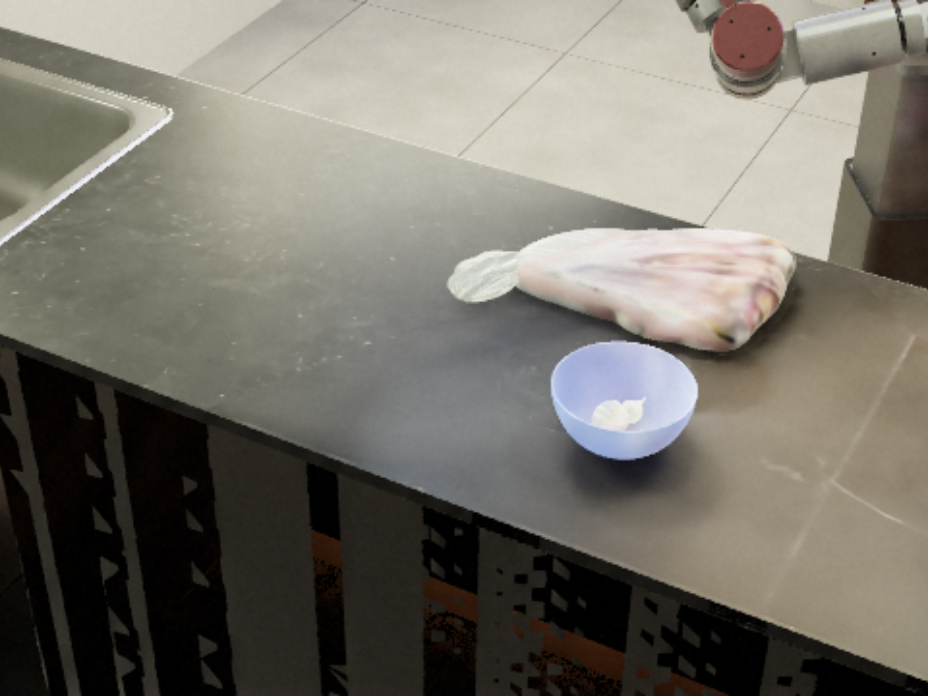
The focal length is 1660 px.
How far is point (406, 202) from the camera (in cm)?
212.8
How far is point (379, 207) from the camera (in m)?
2.117
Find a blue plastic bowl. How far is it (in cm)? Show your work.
Position in the image: (575, 377)
Edges: (553, 401), (696, 401)
Span in pixels = 696 - 553 = 143 px
Actual span ~ 15.3 cm
Depth = focal length * actual span / span in pixels = 1660 * 15.3 / 143 = 177.6 cm
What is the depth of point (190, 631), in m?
2.520
